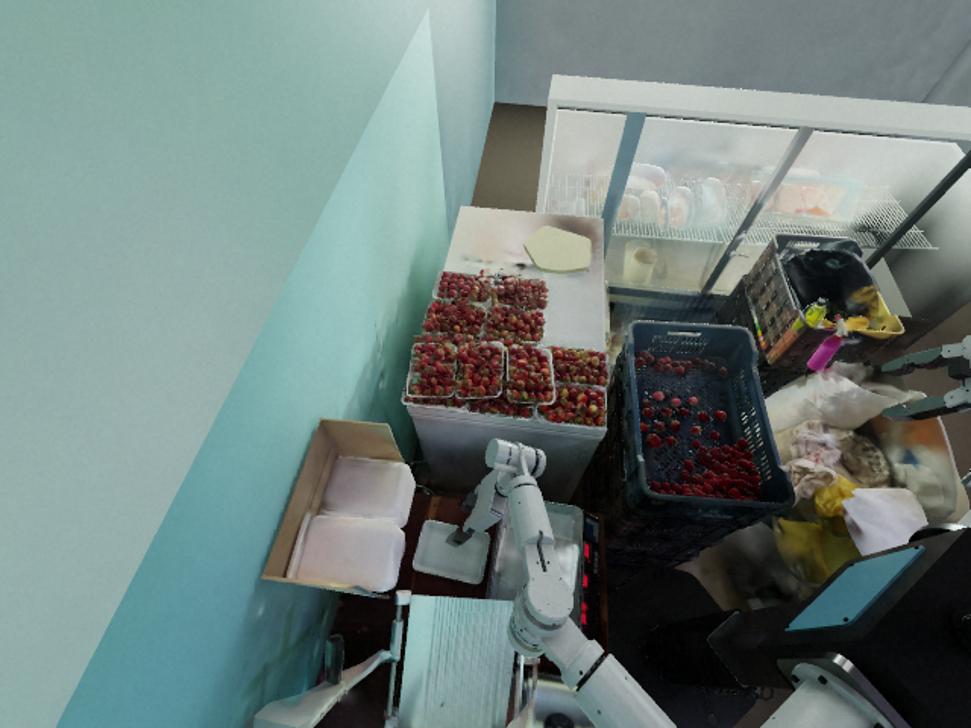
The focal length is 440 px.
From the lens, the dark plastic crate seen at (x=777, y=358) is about 2.02 m away.
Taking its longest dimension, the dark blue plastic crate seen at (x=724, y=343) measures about 0.62 m.
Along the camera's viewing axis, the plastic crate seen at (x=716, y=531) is 1.42 m out.
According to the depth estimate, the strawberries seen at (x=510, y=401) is 1.37 m from the camera.
